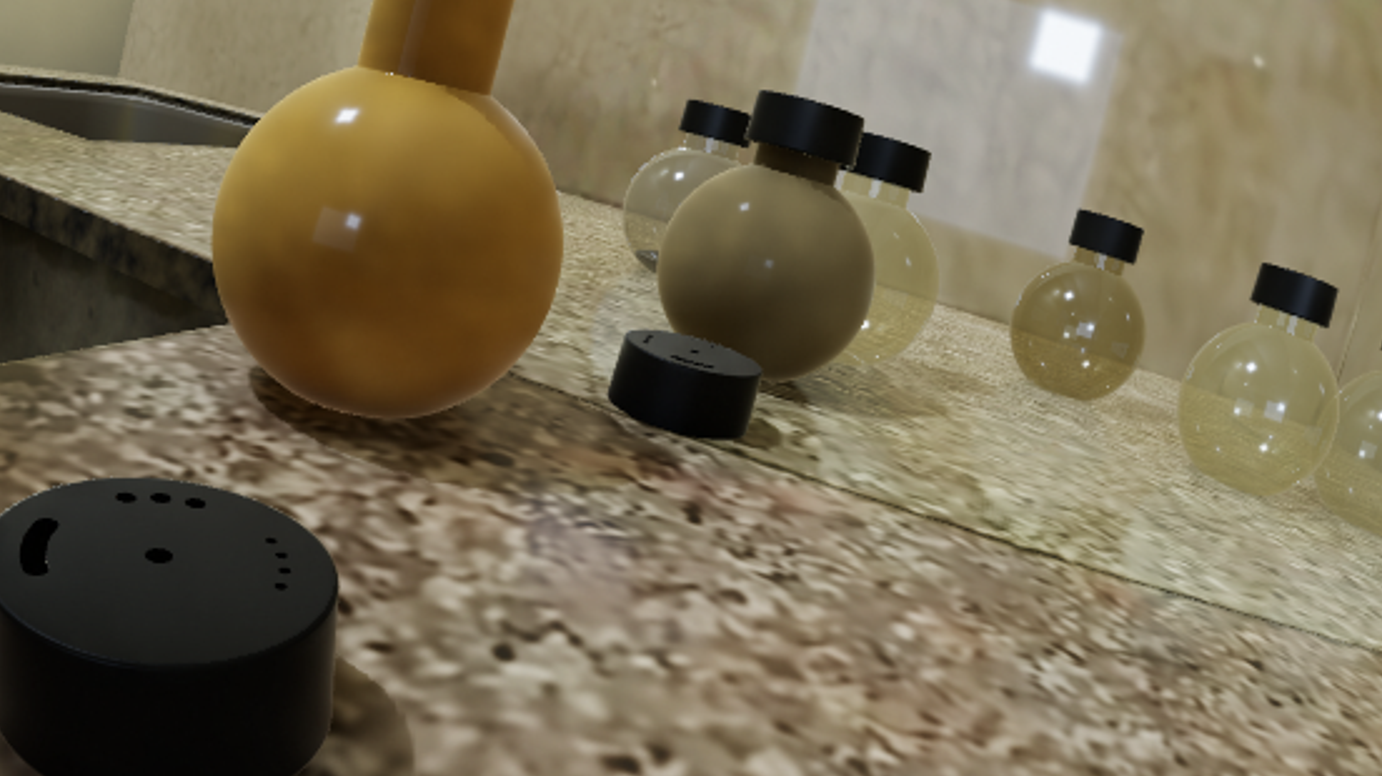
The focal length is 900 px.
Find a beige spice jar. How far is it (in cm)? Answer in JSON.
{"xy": [724, 269], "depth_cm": 29.6}
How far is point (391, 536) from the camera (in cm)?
14.3
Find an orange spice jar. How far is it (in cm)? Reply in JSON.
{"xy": [359, 251], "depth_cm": 16.2}
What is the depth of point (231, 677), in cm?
7.2
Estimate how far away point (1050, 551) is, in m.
0.211
